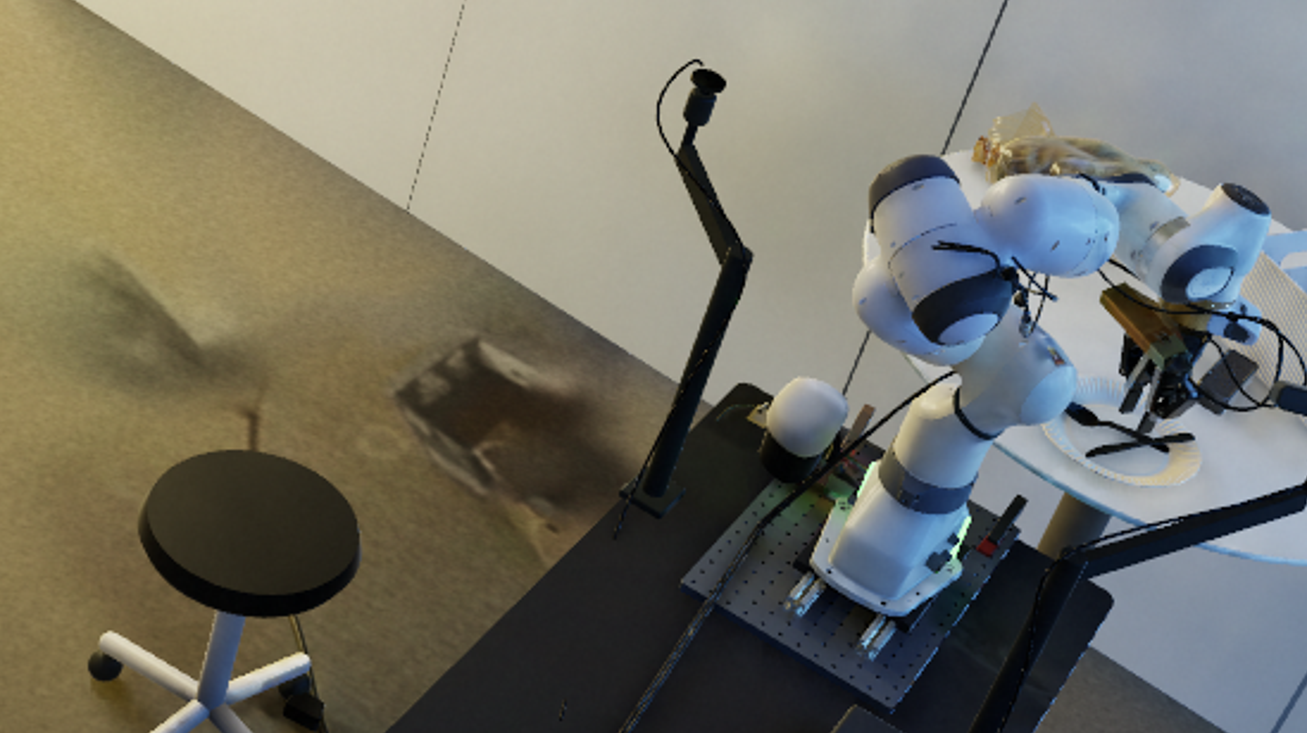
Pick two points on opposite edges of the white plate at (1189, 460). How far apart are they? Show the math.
Physical size: about 20.7 cm
Edges: (1047, 437), (1198, 471)
Apparent size = sqrt((1198 - 1047)^2 + (471 - 437)^2) = 155 px
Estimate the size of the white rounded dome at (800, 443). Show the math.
Physical size: about 14.3 cm
Edges: (792, 483), (815, 378)
Apparent size = sqrt((815 - 792)^2 + (483 - 378)^2) = 107 px
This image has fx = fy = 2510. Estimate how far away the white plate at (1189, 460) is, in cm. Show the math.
Distance = focal length * physical size / apparent size = 2510 * 20.7 / 155 = 335.2 cm
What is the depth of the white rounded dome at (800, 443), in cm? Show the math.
Distance = focal length * physical size / apparent size = 2510 * 14.3 / 107 = 335.4 cm
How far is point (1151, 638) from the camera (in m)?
4.626
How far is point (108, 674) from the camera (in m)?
3.881
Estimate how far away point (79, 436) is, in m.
4.321
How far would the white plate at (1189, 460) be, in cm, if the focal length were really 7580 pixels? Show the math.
Distance = focal length * physical size / apparent size = 7580 * 20.7 / 155 = 1012.3 cm
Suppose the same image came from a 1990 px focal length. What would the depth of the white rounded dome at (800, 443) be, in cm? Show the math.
Distance = focal length * physical size / apparent size = 1990 * 14.3 / 107 = 266.0 cm
